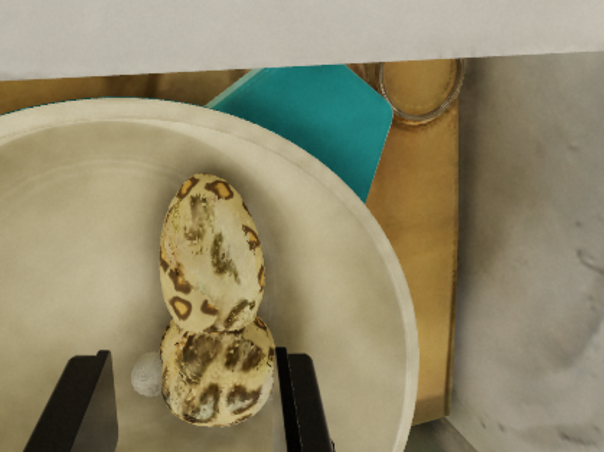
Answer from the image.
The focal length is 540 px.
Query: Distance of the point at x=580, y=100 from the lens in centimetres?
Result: It's roughly 14.6 centimeters from the lens.
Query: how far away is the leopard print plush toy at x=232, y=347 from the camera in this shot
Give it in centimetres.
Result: Depth: 13.8 centimeters.
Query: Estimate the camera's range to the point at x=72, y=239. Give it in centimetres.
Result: Roughly 14.0 centimeters.
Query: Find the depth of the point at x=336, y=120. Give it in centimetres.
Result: 10.7 centimeters, roughly.
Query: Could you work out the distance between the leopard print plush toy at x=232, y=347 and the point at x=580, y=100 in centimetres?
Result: Best guess: 10.9 centimeters.
